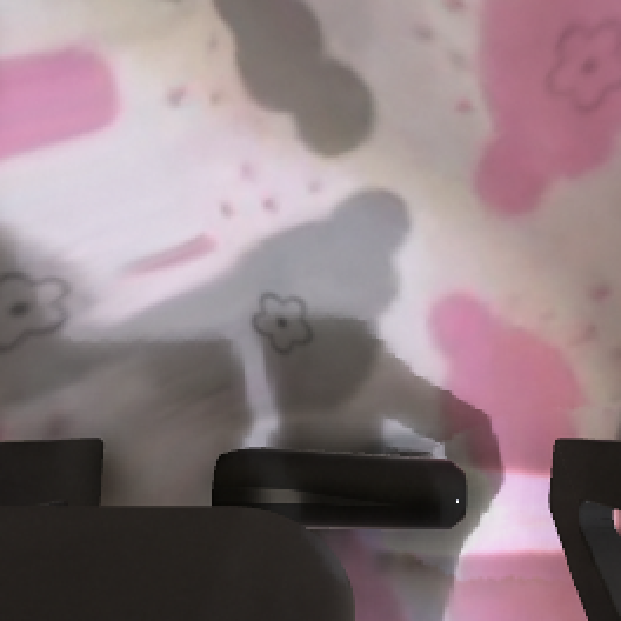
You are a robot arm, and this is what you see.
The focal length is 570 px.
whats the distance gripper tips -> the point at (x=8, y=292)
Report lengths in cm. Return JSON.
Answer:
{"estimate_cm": 7.1}
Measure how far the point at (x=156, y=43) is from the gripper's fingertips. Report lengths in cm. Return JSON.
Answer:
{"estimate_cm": 10.8}
